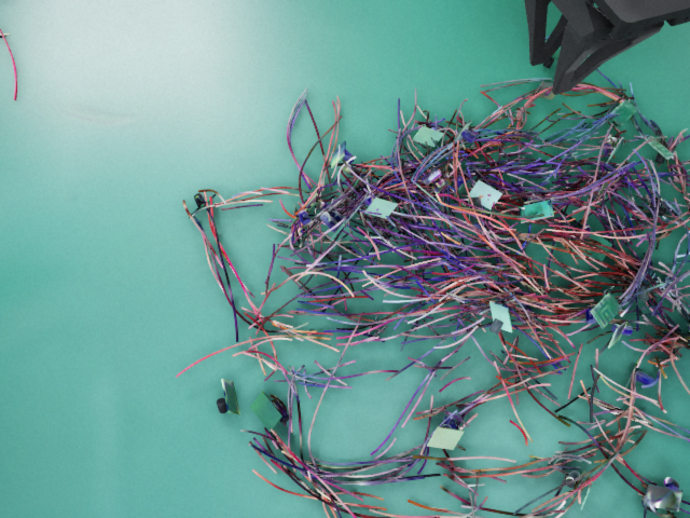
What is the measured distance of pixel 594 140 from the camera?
607 mm

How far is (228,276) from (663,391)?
318 mm

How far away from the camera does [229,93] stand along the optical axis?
63.3cm

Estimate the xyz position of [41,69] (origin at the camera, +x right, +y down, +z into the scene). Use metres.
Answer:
(-0.263, -0.164, 0.647)

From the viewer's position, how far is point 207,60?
649 mm

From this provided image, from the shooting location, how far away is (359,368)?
52.6 cm

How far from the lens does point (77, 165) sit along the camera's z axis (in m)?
0.603

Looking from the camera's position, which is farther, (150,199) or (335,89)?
(335,89)

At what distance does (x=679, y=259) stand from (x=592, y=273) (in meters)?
0.076

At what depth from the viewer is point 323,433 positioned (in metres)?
0.506

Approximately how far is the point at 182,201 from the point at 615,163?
0.341 metres

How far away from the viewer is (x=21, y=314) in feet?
1.794

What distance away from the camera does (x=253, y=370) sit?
52.6cm

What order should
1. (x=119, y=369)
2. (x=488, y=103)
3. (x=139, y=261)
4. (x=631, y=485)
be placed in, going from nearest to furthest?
1. (x=631, y=485)
2. (x=119, y=369)
3. (x=139, y=261)
4. (x=488, y=103)

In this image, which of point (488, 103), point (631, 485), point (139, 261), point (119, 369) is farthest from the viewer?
point (488, 103)

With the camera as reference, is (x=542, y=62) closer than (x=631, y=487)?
No

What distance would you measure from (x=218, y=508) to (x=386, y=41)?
410 millimetres

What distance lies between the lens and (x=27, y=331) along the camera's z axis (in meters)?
0.541

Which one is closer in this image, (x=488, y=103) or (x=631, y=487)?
(x=631, y=487)

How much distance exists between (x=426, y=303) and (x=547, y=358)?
9.4cm

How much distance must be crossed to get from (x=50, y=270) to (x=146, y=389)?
124 mm

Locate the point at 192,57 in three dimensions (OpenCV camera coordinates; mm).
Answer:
(-133, -176, 650)

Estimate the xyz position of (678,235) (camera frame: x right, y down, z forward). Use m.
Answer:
(0.255, -0.018, 0.569)
